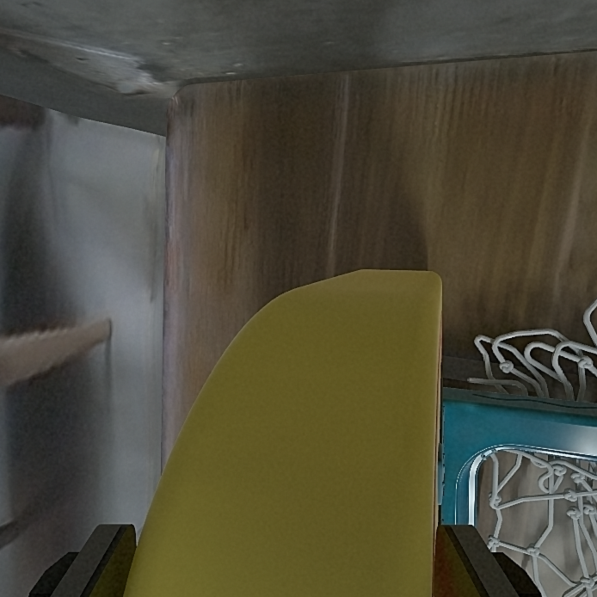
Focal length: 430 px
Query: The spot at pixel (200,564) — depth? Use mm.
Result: The depth is 80 millimeters.
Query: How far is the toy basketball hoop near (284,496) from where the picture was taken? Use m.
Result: Maybe 0.084 meters.
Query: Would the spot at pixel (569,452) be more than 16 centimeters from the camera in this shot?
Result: yes
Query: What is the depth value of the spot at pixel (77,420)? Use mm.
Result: Estimated at 369 millimeters.
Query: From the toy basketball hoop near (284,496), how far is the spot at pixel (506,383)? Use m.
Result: It comes to 0.256 meters.
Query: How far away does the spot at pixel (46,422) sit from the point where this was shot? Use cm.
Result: 34.0 centimeters, roughly.
